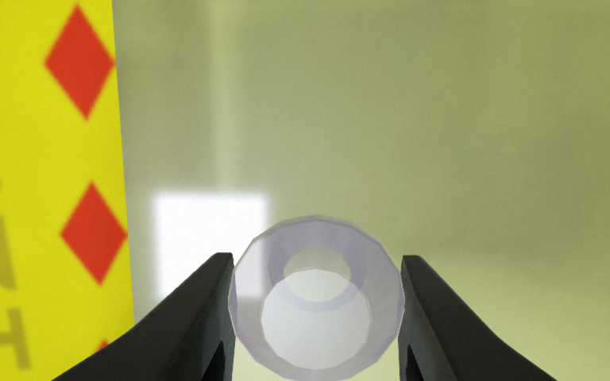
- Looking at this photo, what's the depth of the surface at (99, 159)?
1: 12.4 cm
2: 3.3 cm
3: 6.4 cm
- 1
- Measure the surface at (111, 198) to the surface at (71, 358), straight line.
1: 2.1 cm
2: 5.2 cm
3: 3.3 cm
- 3
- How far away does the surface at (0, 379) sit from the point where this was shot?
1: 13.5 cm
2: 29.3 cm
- 1
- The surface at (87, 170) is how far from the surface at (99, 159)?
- 0.3 cm.
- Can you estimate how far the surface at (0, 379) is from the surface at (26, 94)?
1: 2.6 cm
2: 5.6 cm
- 2
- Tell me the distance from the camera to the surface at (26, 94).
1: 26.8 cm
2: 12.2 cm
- 2
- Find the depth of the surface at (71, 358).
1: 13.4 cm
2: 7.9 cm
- 1
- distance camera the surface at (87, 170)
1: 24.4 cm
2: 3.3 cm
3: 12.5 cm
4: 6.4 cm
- 3
